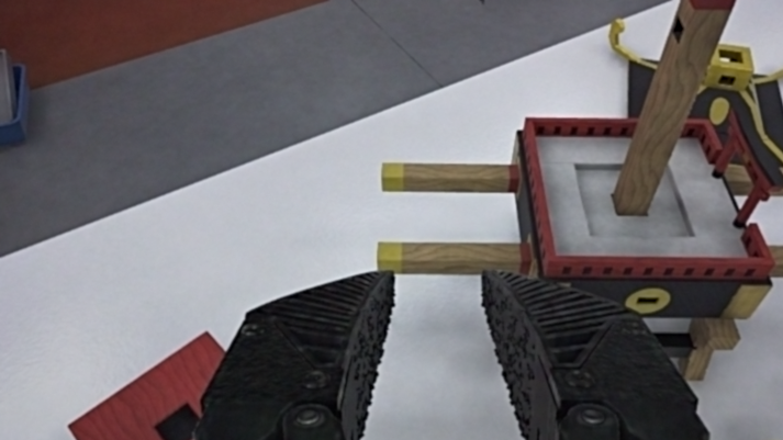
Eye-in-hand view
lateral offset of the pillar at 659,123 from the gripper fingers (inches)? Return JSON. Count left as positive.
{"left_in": -4}
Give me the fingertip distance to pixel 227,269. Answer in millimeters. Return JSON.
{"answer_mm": 266}
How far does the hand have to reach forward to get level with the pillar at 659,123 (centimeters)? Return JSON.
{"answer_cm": 13}
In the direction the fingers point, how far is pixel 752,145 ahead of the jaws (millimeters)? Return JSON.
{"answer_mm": 145}
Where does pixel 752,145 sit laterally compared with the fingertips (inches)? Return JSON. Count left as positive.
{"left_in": -6}
